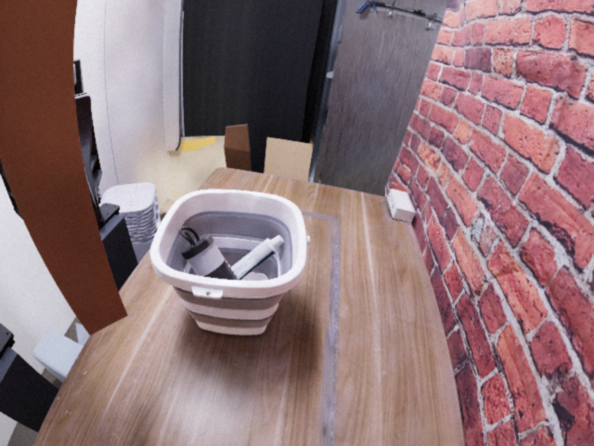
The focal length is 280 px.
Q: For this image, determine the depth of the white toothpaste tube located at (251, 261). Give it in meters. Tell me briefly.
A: Somewhere near 0.511 m.
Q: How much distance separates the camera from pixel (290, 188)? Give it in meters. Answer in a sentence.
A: Pixel (290, 188) sits about 0.973 m away.
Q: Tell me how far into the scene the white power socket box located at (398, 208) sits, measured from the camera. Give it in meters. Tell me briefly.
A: Depth: 0.871 m.
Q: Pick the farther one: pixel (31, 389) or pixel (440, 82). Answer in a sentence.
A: Pixel (440, 82) lies farther out.
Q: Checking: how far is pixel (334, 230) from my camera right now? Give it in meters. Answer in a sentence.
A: It's 0.802 m away.
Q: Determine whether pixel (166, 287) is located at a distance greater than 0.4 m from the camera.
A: yes
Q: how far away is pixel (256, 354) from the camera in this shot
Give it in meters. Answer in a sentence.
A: Pixel (256, 354) sits about 0.464 m away.
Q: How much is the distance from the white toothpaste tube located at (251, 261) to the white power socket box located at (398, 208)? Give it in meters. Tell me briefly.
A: About 0.565 m.
